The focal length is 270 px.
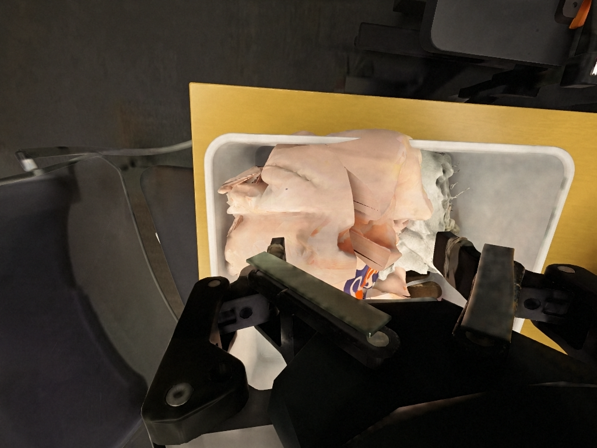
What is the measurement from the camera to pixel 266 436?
65 millimetres

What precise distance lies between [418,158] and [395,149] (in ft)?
0.134

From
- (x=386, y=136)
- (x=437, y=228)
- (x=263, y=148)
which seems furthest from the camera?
(x=263, y=148)

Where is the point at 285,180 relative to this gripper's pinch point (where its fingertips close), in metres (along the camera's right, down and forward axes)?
(-0.044, -0.039, 0.012)

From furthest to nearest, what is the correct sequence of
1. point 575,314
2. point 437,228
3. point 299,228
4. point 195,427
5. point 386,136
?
point 437,228 > point 386,136 > point 299,228 > point 575,314 > point 195,427

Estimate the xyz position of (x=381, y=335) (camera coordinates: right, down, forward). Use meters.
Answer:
(0.022, 0.029, 0.072)

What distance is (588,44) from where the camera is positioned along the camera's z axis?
0.311m

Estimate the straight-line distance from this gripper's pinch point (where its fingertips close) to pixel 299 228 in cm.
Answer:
3.6

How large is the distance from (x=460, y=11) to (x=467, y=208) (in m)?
0.241

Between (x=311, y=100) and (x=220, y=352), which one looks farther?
(x=311, y=100)

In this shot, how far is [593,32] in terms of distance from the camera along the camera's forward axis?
0.308 m

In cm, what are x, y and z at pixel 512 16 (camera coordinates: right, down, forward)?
(26.2, -25.4, 33.3)

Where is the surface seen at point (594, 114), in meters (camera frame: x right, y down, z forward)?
(0.376, -0.140, 0.346)

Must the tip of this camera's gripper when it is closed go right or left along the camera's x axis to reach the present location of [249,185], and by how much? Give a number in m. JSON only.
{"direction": "left", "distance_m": 0.073}

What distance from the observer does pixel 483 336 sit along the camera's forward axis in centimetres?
6.9

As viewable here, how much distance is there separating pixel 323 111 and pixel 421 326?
0.315 metres

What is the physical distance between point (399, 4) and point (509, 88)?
580 mm

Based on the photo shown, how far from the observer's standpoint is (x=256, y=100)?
0.342m

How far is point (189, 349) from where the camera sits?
0.248 ft

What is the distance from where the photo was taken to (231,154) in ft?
0.839

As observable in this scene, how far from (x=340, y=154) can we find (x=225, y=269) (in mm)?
155

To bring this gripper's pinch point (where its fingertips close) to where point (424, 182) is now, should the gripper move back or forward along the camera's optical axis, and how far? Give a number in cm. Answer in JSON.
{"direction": "forward", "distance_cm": 12.9}

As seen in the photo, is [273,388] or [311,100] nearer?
[273,388]

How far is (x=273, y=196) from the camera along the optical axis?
0.181 meters

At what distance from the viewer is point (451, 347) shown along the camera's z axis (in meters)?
0.072

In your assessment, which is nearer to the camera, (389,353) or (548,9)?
(389,353)

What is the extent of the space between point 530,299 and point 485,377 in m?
0.067
